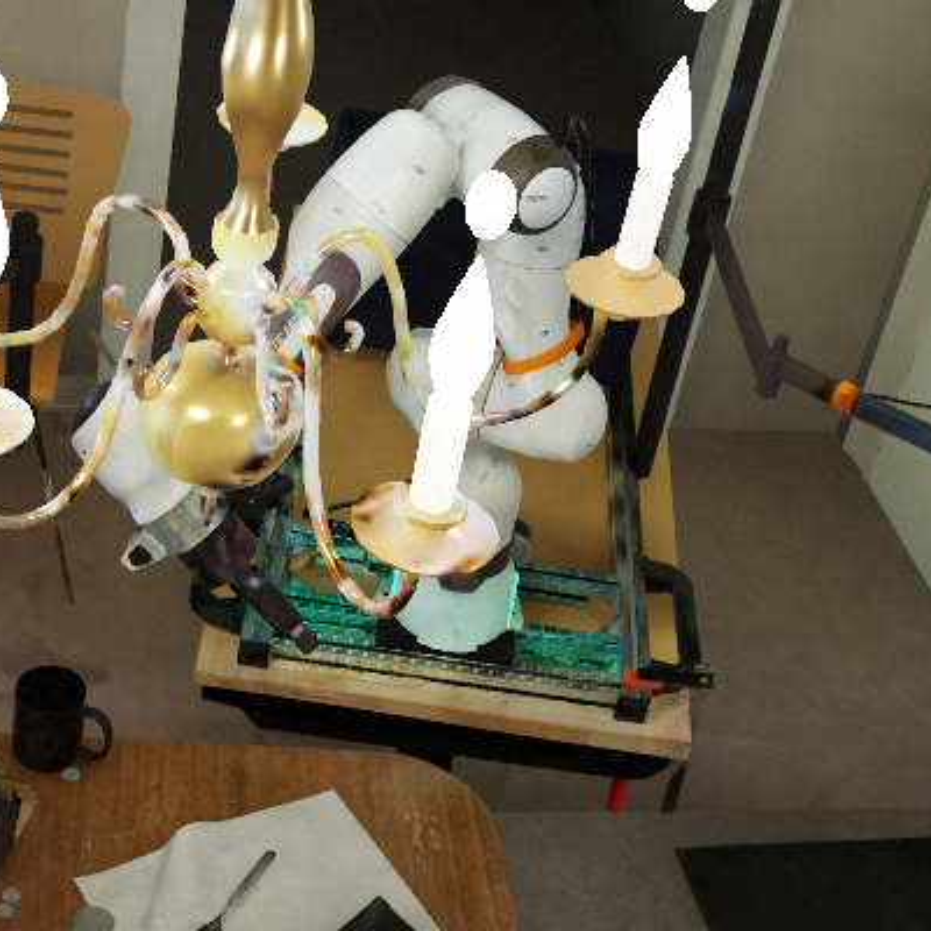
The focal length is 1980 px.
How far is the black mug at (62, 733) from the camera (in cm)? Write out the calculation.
Actual size ≈ 11.7 cm
Edges: (62, 668), (62, 770)
Size in pixels = 770 − 668 = 102 px
Depth = focal length × actual size / size in pixels = 1980 × 11.7 / 102 = 227.1 cm
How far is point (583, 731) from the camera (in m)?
2.413
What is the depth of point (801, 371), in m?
2.232
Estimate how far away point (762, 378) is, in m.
2.265
